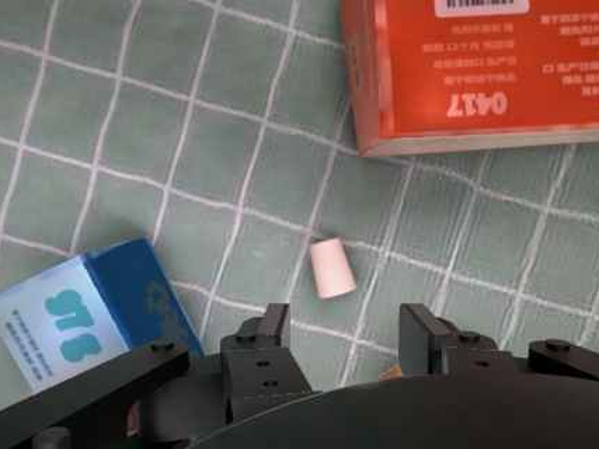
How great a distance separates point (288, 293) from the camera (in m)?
0.259

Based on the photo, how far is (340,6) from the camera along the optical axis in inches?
9.70

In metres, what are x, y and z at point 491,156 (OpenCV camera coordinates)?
(0.100, -0.035, 0.253)

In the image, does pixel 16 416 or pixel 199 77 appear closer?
pixel 16 416

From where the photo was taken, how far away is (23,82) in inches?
10.07

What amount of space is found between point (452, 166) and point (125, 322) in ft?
0.571

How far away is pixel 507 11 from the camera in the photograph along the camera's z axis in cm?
20.4

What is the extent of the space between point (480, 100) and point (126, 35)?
0.175m

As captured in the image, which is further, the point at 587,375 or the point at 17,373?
the point at 17,373

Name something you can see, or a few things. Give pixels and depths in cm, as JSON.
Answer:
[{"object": "pale pink cap", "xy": [323, 260], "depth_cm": 24.0}]

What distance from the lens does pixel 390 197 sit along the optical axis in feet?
0.831

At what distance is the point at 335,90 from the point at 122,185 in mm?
121

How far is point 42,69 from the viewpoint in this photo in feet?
0.837

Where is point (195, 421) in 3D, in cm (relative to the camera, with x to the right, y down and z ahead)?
(-2.3, 4.4, 11.0)

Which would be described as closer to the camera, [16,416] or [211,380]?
[16,416]

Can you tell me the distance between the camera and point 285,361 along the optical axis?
8.9cm

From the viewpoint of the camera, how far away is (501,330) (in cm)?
25.9

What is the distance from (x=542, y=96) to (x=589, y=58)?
0.025 metres
